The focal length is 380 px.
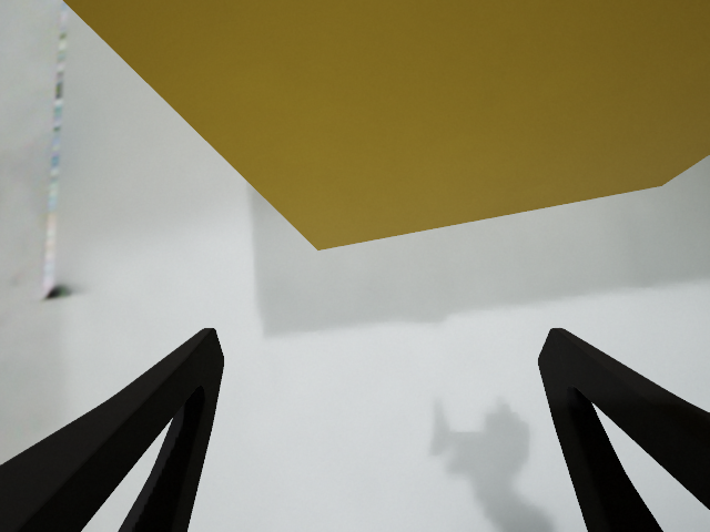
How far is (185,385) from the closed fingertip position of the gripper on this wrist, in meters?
0.05

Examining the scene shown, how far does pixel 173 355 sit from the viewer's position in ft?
0.28

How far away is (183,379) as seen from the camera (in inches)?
3.28

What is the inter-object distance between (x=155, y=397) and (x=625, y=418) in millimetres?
91

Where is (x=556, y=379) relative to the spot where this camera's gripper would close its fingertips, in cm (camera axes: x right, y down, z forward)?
(4.5, 0.8, -0.7)

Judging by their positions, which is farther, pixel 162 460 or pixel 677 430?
pixel 162 460

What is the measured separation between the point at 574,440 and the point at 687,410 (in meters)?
0.03

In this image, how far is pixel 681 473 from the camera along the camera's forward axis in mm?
63

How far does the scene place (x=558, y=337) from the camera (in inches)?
3.85

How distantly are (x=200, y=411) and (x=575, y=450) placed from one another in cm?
9.1

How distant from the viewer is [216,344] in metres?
0.10

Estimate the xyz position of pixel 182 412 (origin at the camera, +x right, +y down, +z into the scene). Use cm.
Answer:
(-4.2, 3.6, 9.3)

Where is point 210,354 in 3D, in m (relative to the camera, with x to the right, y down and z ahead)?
(-0.037, 0.023, 0.098)

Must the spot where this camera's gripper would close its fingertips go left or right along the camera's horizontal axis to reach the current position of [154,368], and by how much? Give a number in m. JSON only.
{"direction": "left", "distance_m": 0.050}

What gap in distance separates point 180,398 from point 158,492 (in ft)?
0.07

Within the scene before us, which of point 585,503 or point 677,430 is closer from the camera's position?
point 677,430

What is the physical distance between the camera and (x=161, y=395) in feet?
0.24

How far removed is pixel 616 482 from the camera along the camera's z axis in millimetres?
85

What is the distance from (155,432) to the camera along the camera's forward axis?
7.3 centimetres

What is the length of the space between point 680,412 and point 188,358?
96 millimetres

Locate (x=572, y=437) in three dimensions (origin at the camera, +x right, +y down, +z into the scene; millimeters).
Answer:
(53, 41, 92)

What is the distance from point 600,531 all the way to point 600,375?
35 millimetres

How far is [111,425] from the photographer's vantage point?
63 millimetres
